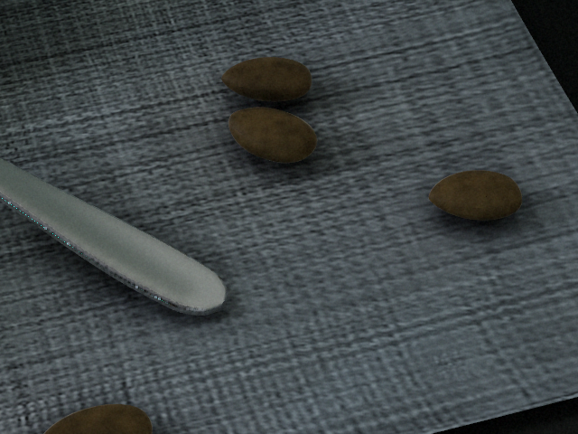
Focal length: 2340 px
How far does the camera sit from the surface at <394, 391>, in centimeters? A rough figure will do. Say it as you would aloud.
Forty-four centimetres.
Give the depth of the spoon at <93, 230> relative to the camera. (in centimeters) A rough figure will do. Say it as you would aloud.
Forty-six centimetres.
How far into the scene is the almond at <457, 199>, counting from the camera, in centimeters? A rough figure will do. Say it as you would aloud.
Forty-seven centimetres.
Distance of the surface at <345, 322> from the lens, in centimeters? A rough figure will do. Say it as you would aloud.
Forty-five centimetres.
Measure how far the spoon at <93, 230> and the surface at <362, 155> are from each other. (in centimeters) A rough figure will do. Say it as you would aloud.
Six centimetres.
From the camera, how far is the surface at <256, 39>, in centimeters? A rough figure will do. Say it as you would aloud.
Fifty-three centimetres.
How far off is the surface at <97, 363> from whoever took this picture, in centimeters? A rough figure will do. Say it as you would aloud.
Forty-five centimetres.
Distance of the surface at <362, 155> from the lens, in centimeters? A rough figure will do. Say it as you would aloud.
Fifty centimetres.
